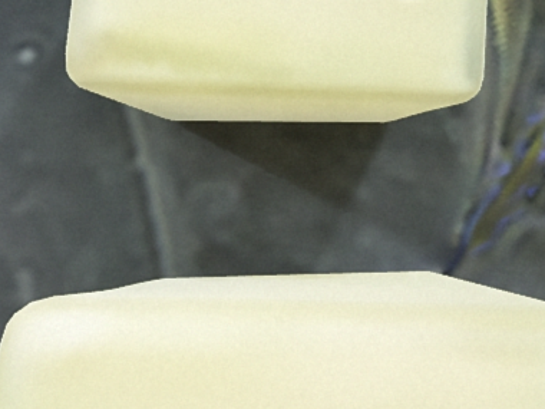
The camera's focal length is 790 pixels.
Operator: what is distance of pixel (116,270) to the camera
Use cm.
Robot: 20.1 centimeters
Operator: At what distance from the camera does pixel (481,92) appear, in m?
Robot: 0.214 meters
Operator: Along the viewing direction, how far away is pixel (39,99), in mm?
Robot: 205 millimeters
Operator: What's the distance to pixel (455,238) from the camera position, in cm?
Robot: 20.9 centimeters
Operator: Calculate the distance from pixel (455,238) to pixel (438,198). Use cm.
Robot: 1.1 centimeters
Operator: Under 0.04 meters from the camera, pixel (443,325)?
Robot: nope
